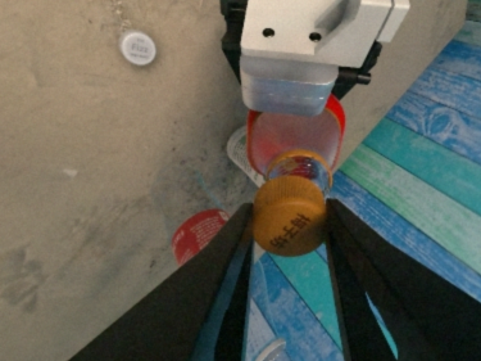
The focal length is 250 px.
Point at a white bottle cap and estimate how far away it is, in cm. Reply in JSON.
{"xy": [127, 44], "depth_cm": 22.8}
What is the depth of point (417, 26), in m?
0.52
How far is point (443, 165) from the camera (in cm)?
55.2
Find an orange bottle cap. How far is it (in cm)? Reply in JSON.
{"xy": [293, 203], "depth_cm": 8.5}
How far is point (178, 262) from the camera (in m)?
0.24
